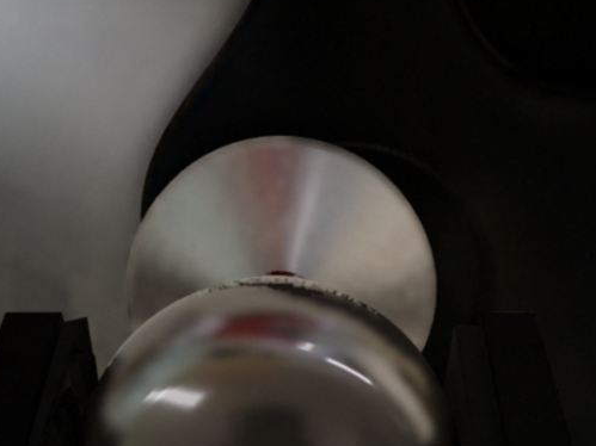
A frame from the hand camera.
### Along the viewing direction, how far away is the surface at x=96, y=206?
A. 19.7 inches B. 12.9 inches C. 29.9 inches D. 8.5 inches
D.

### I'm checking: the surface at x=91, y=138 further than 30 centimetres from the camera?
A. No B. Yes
A.

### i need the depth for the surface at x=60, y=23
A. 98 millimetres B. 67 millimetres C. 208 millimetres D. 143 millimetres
C.

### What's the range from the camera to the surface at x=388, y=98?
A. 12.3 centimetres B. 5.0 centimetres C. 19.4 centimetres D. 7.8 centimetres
C.

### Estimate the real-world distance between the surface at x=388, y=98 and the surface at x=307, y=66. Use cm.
1.9 centimetres

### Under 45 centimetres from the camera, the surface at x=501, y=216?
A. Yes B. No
A.

